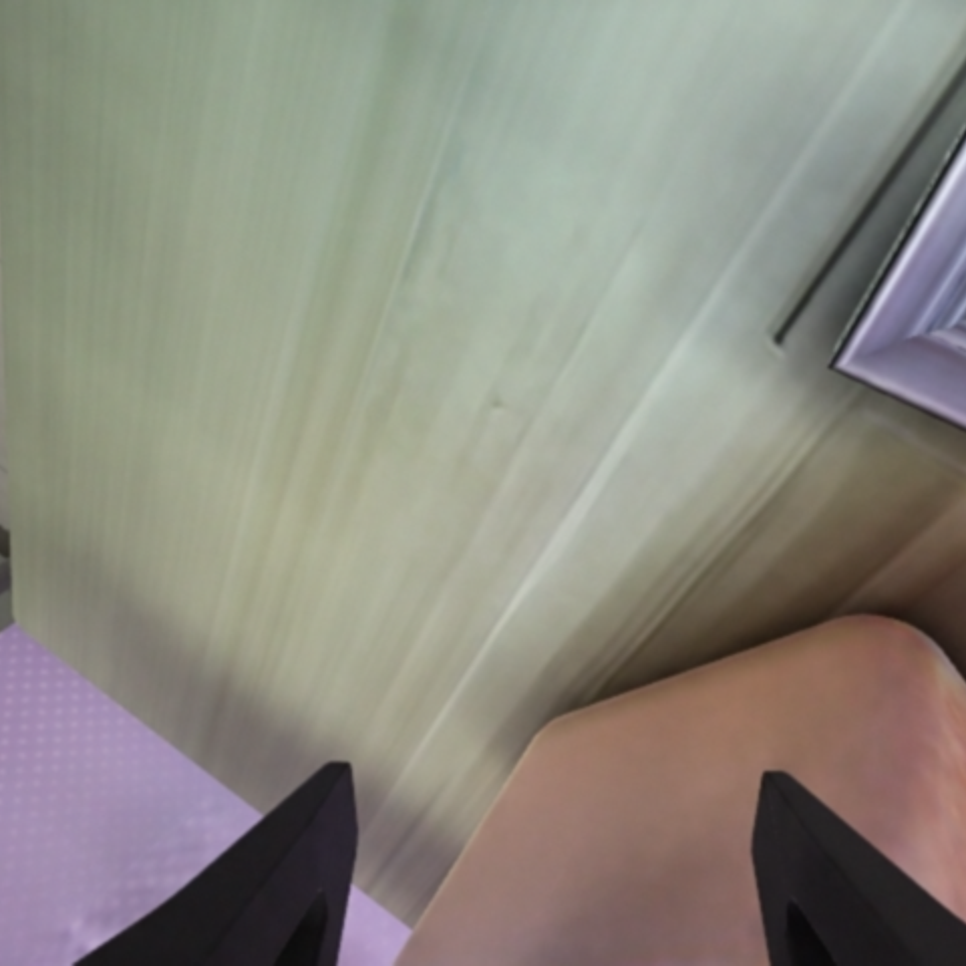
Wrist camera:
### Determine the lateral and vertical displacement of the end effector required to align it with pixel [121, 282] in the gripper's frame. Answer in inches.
7.0 to the left, 1.0 up

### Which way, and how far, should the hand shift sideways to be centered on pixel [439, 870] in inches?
2.5 to the left

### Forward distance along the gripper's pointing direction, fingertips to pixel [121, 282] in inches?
10.0

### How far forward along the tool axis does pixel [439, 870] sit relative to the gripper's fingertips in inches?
9.7

